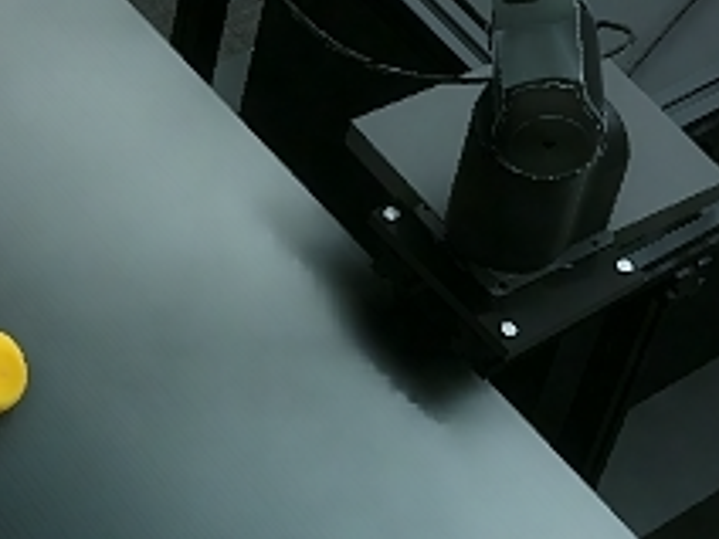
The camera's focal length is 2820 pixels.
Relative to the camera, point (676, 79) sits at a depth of 1.8 meters.
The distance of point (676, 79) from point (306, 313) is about 0.3 meters.
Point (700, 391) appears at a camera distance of 2.3 meters.
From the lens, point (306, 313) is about 1.7 meters away.
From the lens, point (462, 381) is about 1.7 meters away.
